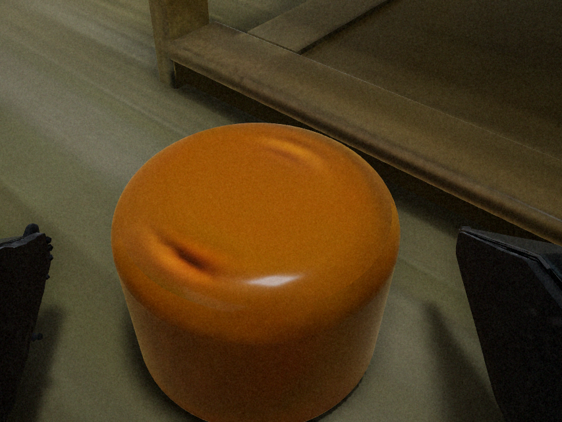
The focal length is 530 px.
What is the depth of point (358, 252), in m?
0.083
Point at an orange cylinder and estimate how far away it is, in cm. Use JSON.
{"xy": [209, 394], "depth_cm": 9.2}
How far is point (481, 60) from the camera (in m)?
0.169
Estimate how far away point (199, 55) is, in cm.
17.1
